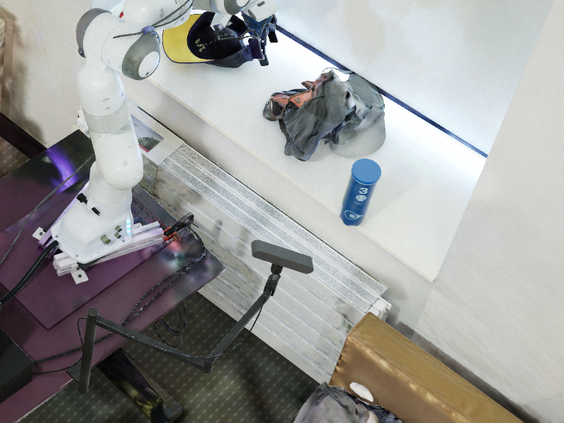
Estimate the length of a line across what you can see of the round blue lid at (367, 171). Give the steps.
True size ≈ 8.0 cm
Opposite edges: (351, 171), (381, 171)
Size in pixels = 381 - 351 = 30 px
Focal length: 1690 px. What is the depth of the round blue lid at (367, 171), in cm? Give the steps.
Distance from the camera = focal length × true size / size in pixels = 1690 × 8.0 / 30 = 450.7 cm
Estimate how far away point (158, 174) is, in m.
4.866
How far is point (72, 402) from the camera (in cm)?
505.2
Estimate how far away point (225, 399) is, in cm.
511.7
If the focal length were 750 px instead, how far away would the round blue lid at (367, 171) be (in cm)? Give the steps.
Distance from the camera = focal length × true size / size in pixels = 750 × 8.0 / 30 = 200.0 cm
